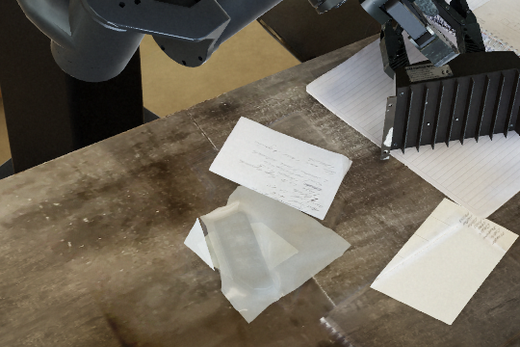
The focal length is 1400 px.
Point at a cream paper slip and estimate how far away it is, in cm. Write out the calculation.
Pixel: (440, 279)
Edge pixels: (412, 236), (478, 287)
Size in the image = √((478 − 412)² + (287 − 236)²) = 83 px
Real size ≈ 9.9 cm
Distance = focal length × real size ÷ size in the image = 1400 × 9.9 ÷ 83 = 167.0 cm
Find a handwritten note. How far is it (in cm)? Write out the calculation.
Pixel: (267, 149)
Edge pixels: (226, 141), (337, 189)
Size in the image = √((337 − 226)² + (189 − 141)²) = 121 px
Real size ≈ 14.6 cm
Distance = focal length × real size ÷ size in the image = 1400 × 14.6 ÷ 121 = 168.9 cm
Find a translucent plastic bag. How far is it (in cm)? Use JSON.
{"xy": [271, 254], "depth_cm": 158.5}
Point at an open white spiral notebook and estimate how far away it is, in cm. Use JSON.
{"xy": [487, 178], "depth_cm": 167.5}
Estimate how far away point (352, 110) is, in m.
1.753
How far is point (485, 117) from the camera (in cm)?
169.8
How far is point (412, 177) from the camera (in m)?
1.680
